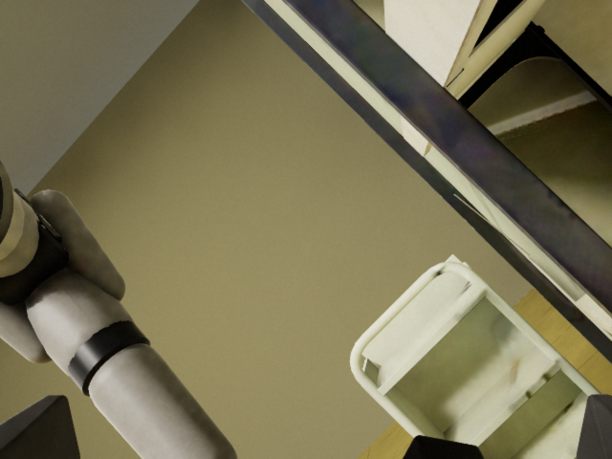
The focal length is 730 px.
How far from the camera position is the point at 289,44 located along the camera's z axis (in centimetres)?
137.3

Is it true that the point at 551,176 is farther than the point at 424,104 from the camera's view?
Yes

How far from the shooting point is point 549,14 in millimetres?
1199

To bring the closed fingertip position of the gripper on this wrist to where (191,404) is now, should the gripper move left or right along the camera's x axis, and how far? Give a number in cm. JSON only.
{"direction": "left", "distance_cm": 8.9}

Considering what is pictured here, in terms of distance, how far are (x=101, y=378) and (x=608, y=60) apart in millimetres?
953

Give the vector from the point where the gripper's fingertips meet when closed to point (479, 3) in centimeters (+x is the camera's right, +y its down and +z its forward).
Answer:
(6.0, -11.2, 15.1)

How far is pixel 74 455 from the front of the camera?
112 mm

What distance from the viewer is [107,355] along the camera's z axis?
0.55 m

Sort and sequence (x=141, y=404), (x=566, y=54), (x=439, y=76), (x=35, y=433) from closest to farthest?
(x=35, y=433), (x=439, y=76), (x=141, y=404), (x=566, y=54)

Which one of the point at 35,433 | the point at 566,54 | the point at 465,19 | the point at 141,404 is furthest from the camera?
the point at 566,54

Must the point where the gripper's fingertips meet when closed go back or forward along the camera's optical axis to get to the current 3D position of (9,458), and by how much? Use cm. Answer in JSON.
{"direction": "back", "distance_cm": 2.2}

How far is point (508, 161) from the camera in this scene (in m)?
0.45

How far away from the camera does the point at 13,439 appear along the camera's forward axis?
9.1 cm

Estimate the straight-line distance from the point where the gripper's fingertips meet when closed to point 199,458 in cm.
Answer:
43.4

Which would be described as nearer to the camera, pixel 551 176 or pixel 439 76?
pixel 439 76

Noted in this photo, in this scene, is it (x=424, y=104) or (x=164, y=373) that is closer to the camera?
(x=424, y=104)

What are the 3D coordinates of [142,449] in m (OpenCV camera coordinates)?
(-0.120, 0.161, 0.533)

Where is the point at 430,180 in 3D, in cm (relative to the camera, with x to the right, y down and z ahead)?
(23.1, -9.1, 134.8)

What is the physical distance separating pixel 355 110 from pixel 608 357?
0.64 metres

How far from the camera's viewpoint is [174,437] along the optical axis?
20.62 inches

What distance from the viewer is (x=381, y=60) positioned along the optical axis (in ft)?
1.51

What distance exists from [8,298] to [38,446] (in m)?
0.51

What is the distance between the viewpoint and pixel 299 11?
467mm

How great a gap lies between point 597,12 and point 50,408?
1.09m

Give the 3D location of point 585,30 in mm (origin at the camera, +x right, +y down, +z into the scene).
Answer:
(432, -308, 1126)

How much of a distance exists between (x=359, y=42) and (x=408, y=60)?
1.32 inches
